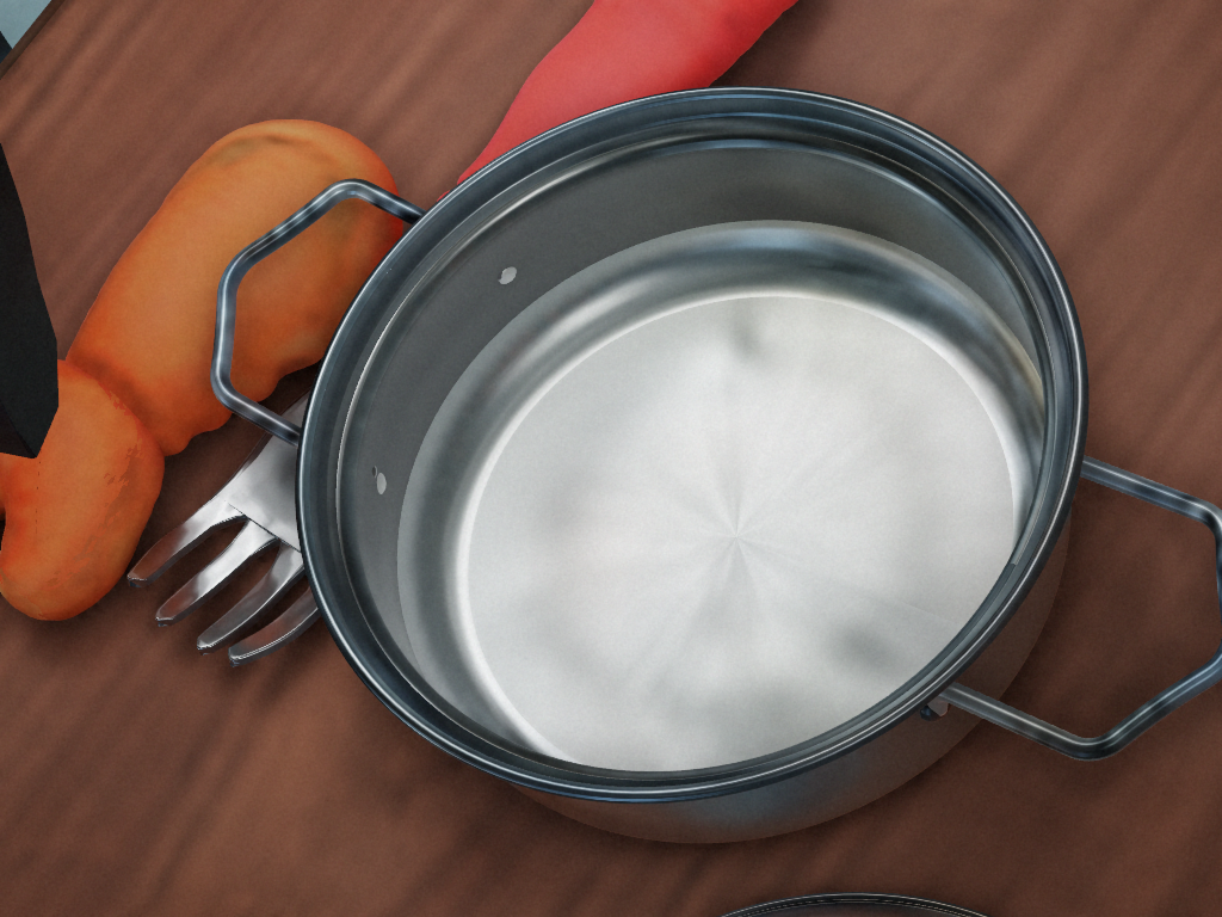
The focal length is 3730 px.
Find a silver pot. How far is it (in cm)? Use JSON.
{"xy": [769, 543], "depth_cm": 48.4}
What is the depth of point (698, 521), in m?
0.488
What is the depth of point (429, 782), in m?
0.481
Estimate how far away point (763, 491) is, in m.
0.488
